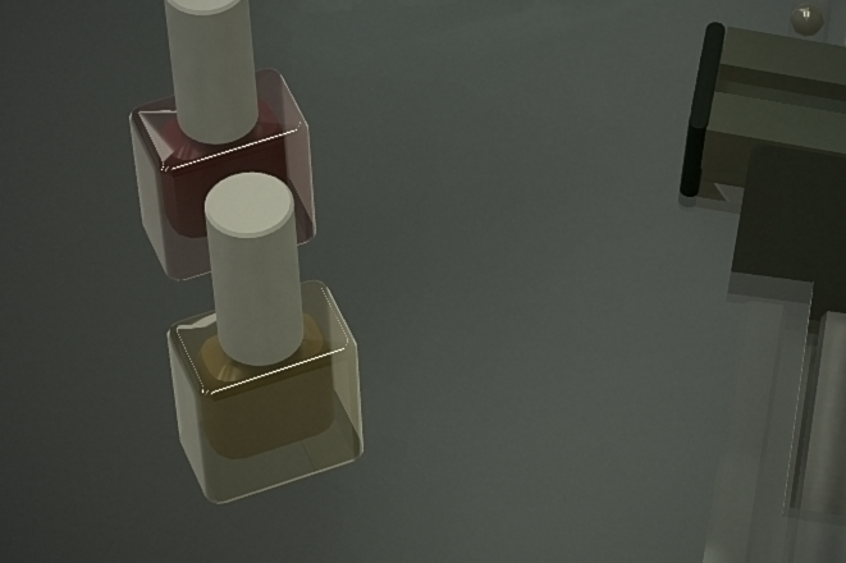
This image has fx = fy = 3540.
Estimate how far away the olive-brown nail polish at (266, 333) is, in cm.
63.6
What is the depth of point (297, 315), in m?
0.627
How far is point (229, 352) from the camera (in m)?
0.631
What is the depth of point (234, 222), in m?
0.607
